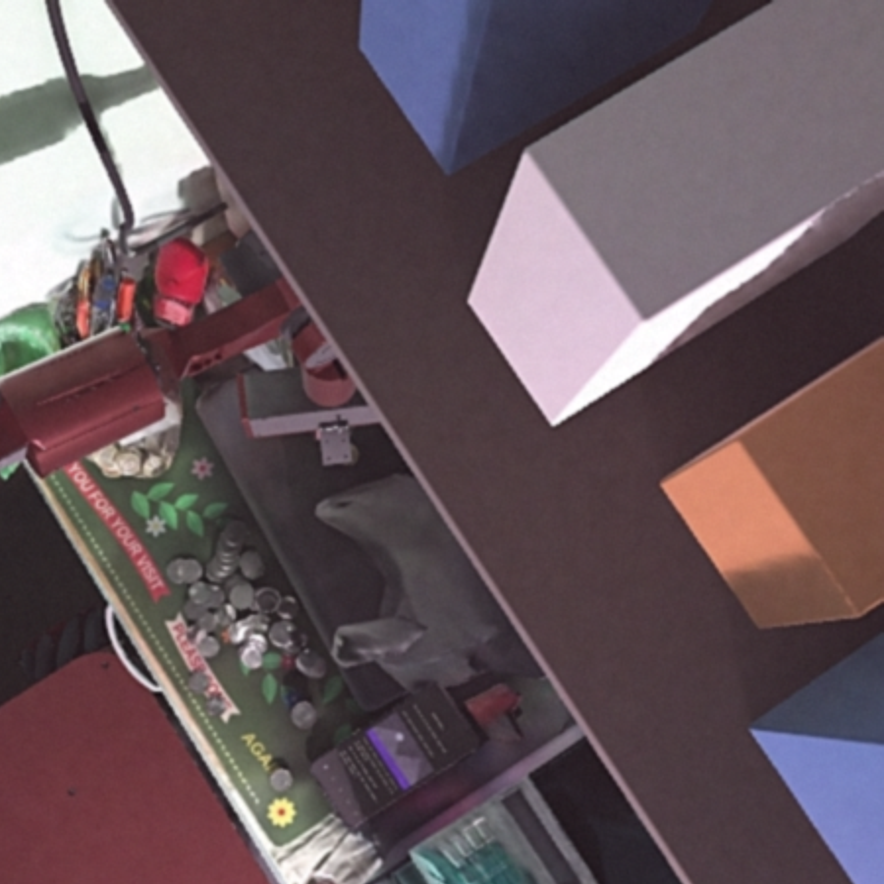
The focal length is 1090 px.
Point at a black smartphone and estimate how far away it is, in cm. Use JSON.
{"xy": [372, 786], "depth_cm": 110.3}
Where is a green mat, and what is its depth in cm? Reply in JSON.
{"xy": [146, 529], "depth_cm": 115.3}
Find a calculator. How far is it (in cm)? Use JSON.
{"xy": [497, 861], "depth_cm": 94.1}
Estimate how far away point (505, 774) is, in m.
1.11
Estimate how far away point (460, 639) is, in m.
1.08
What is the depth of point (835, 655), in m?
0.54
